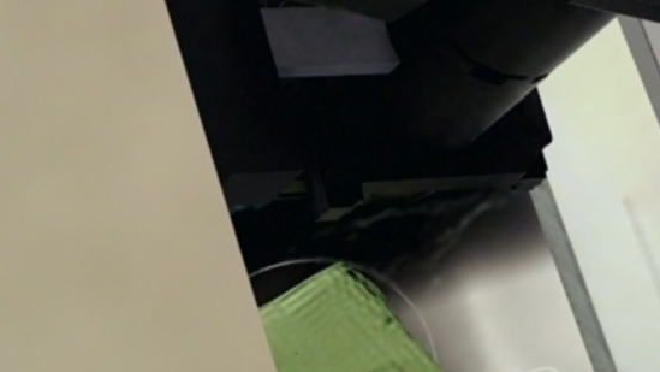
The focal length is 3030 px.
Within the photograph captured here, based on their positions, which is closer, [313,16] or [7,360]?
[7,360]

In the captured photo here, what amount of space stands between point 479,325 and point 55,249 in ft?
1.538

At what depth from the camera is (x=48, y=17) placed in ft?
2.162

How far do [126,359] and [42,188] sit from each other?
0.145 feet

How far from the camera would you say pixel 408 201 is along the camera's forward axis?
1087mm

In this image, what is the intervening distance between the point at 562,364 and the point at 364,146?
0.150m

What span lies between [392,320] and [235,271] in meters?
0.455

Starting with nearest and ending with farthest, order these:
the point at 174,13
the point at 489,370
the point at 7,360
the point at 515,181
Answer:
the point at 7,360, the point at 174,13, the point at 515,181, the point at 489,370

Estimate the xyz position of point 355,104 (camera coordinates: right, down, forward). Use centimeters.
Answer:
(0.8, -2.6, 97.6)

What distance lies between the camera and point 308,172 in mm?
970

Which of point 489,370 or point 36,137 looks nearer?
point 36,137

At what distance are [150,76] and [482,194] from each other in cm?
47.1

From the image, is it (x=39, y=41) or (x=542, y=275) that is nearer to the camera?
(x=39, y=41)

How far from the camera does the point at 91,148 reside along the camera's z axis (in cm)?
64.4

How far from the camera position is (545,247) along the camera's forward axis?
1.100 metres

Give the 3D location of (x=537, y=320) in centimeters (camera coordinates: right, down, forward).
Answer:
(7.5, 4.8, 108.7)

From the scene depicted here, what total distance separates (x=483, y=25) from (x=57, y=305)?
31.8cm

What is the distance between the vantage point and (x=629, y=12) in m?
0.881

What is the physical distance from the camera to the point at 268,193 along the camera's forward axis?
36.47 inches

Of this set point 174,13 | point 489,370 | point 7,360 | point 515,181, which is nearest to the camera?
point 7,360

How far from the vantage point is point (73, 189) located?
63.9 centimetres

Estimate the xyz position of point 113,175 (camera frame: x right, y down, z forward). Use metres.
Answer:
(-0.046, -0.002, 0.640)

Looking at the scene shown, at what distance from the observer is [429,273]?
3.602 ft
